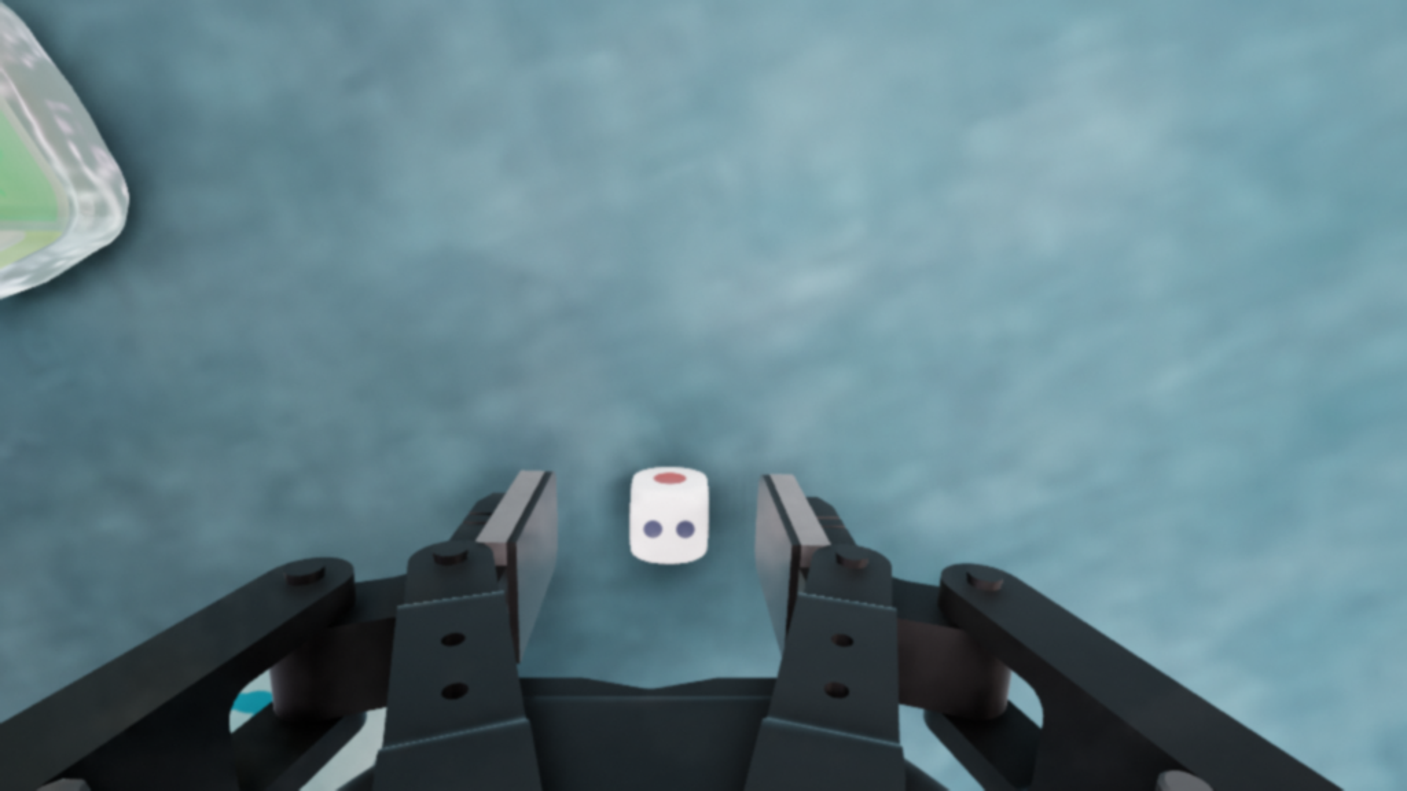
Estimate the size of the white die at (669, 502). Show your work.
Actual span ~ 2.2 cm
Endpoints: (669, 466), (669, 562)
Span in the image = 562 - 466 = 96 px
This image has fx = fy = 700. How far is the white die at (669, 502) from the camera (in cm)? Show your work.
Depth = focal length * actual span / span in the image = 700 * 2.2 / 96 = 16.0 cm
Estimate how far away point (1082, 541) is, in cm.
17.8
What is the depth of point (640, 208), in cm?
15.4
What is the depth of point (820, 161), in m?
0.154
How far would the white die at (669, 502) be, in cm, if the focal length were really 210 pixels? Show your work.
Depth = focal length * actual span / span in the image = 210 * 2.2 / 96 = 4.8 cm
